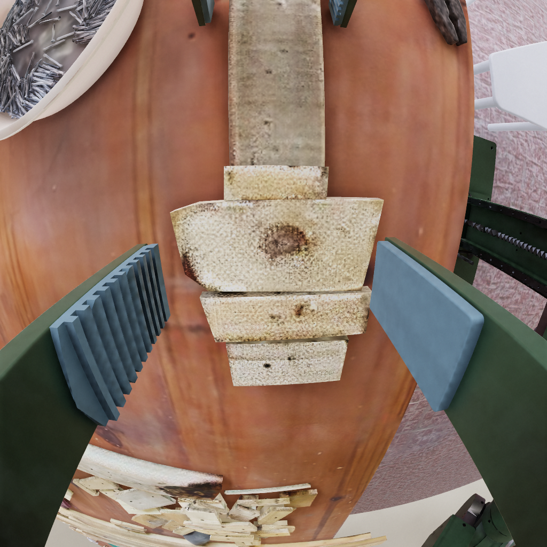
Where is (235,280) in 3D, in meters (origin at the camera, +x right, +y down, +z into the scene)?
(-0.020, 0.003, 0.145)

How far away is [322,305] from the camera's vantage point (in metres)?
0.152

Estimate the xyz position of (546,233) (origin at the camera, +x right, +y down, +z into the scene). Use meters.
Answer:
(0.554, -0.081, 0.381)

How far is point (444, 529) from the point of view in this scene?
0.224 m

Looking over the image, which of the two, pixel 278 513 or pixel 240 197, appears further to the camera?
pixel 278 513

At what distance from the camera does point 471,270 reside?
2.513 ft

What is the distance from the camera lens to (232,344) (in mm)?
160

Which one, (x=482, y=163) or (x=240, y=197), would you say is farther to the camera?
(x=482, y=163)

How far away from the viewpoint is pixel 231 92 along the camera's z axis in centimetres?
11.8

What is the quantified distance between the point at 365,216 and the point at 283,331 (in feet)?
0.253

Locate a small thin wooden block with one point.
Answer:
[307,183]

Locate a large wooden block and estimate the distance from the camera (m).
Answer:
[305, 262], 0.142 m

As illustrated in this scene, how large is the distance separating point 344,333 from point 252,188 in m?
0.096

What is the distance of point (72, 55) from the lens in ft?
0.359

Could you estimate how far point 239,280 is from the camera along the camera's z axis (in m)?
0.145

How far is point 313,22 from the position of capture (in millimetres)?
104

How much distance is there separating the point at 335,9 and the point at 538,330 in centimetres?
33.8

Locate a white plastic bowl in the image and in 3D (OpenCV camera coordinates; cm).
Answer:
(107, 41), at (-8.7, -12.1, 9.5)

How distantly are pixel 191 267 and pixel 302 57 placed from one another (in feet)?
0.401

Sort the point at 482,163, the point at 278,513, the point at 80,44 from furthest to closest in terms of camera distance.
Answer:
the point at 482,163
the point at 278,513
the point at 80,44
